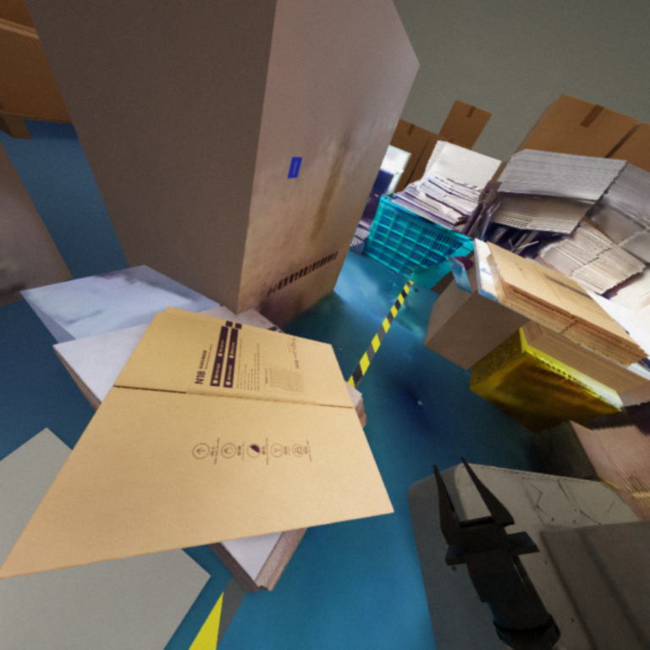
### Find the distance between the flat brown carton located at 247,442 and the camera.
1. 57.3 cm
2. 22.7 cm
3. 36.1 cm
4. 14.3 cm
3. 36.1 cm

### The spot at 61,446 — depth?
1. 51.9 cm
2. 28.7 cm
1. 51.9 cm

### how far away is the spot at 208,108 from the camera in this shot
1. 69.0 cm
2. 37.5 cm
2. 37.5 cm

### Now determine: the spot at 504,583 or the spot at 309,152, which is farther from the camera?
1. the spot at 309,152
2. the spot at 504,583
1. the spot at 309,152

### Depth reading at the teal plastic crate located at 401,229?
1. 306.1 cm
2. 154.7 cm
2. 154.7 cm

### what depth is the spot at 142,558 at
1. 44.4 cm
2. 29.2 cm
1. 44.4 cm

### Estimate the distance between the camera and the spot at 453,182.
1. 132.2 cm
2. 250.4 cm
1. 132.2 cm

